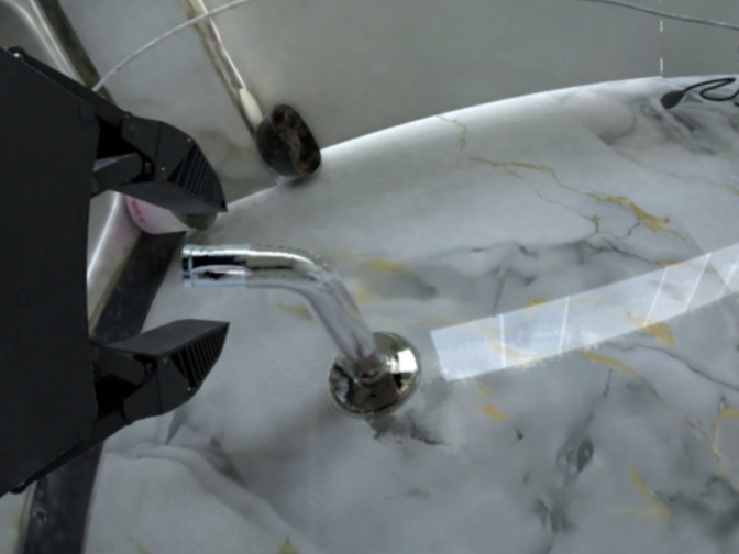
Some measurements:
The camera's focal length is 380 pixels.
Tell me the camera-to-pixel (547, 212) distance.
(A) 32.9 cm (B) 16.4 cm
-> (A) 32.9 cm
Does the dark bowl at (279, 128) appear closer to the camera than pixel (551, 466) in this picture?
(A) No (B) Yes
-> (A) No
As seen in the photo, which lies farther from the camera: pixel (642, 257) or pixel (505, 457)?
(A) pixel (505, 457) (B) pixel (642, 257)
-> (B) pixel (642, 257)
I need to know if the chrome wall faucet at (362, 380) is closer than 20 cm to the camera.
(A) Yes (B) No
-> (B) No
